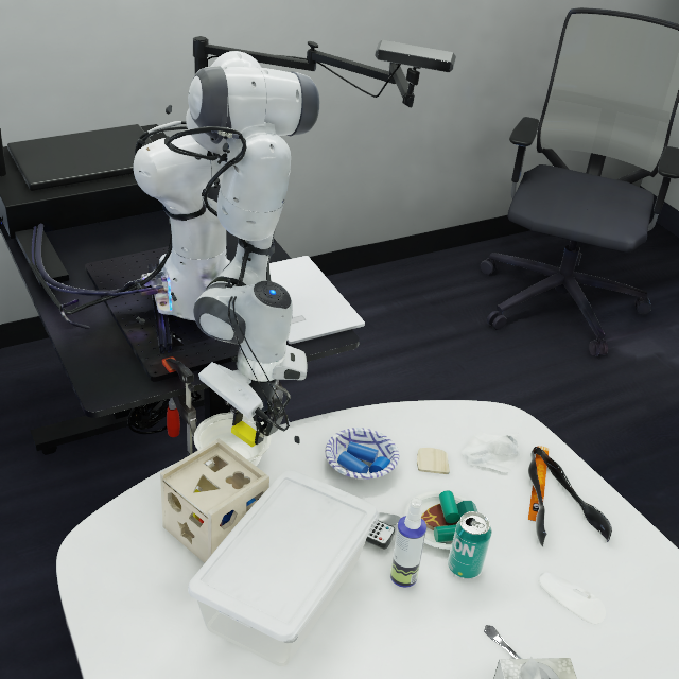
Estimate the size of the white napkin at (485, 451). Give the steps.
True size: about 12.5 cm
Opposite edges: (461, 451), (519, 452)
Size in pixels = sqrt((519 - 461)^2 + (452 - 451)^2) = 58 px
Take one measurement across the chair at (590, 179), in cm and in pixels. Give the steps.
True size: about 105.6 cm
Opposite edges: (564, 293), (629, 12)
Size in pixels = sqrt((629 - 564)^2 + (293 - 12)^2) = 288 px
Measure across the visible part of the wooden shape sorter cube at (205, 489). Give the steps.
True size: about 19.9 cm
Opposite edges: (169, 533), (237, 453)
Size in pixels = sqrt((237 - 169)^2 + (533 - 453)^2) = 105 px
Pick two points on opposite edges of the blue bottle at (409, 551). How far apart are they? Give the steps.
True size: about 5.1 cm
Opposite edges: (393, 549), (422, 554)
Size in pixels = sqrt((422 - 393)^2 + (554 - 549)^2) = 29 px
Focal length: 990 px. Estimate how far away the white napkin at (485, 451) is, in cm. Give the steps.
Distance from the camera = focal length * true size / size in pixels = 990 * 12.5 / 58 = 213.4 cm
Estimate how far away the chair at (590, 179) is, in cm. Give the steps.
Distance from the camera = focal length * true size / size in pixels = 990 * 105.6 / 288 = 363.0 cm
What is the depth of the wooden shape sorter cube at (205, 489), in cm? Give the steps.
Distance from the camera = focal length * true size / size in pixels = 990 * 19.9 / 105 = 187.6 cm
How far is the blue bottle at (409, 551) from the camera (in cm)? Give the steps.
Distance from the camera = focal length * true size / size in pixels = 990 * 5.1 / 29 = 174.1 cm
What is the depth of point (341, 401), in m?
3.373
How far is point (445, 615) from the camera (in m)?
1.753
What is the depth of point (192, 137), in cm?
180.2
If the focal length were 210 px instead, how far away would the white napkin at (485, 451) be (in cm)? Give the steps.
Distance from the camera = focal length * true size / size in pixels = 210 * 12.5 / 58 = 45.3 cm
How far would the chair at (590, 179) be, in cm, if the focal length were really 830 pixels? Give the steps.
Distance from the camera = focal length * true size / size in pixels = 830 * 105.6 / 288 = 304.3 cm
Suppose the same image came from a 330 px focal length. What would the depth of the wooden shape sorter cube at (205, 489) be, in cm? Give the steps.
Distance from the camera = focal length * true size / size in pixels = 330 * 19.9 / 105 = 62.5 cm
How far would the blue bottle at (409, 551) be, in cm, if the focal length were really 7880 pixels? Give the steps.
Distance from the camera = focal length * true size / size in pixels = 7880 * 5.1 / 29 = 1385.8 cm
